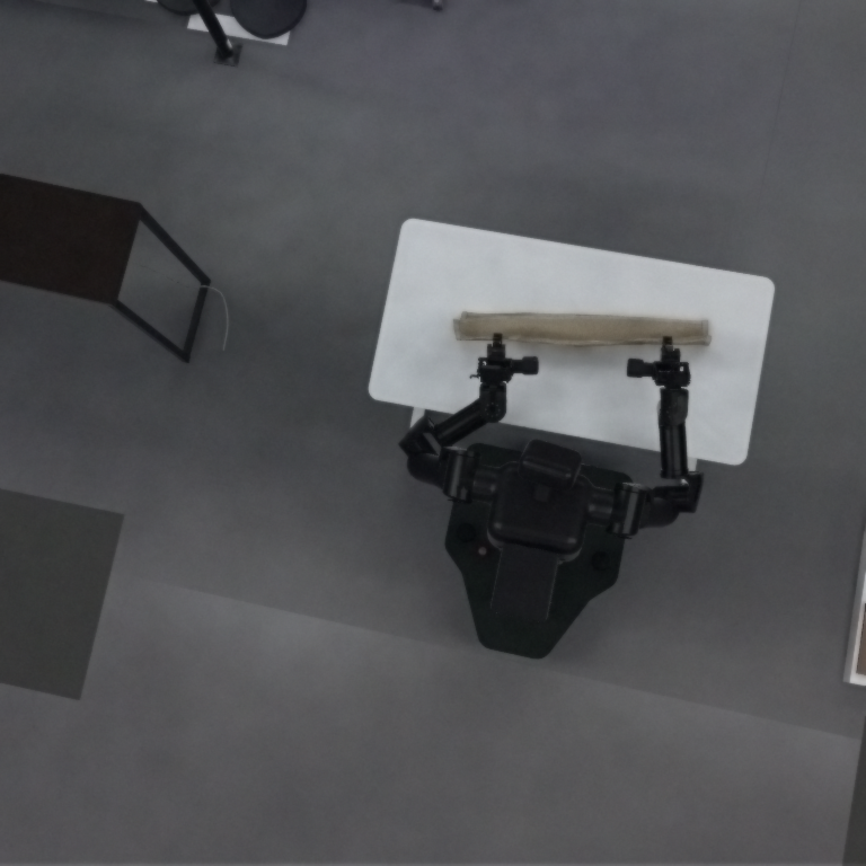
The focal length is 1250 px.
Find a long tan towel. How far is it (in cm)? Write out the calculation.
Pixel: (576, 325)
Edge pixels: (454, 327), (708, 334)
Apparent size = √((708 − 454)² + (334 − 327)²) = 254 px
Actual size ≈ 79.2 cm
Distance = focal length × actual size ÷ apparent size = 1250 × 79.2 ÷ 254 = 389.8 cm
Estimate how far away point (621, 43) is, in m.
4.891
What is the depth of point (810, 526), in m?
4.564
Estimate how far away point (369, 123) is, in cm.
491.8
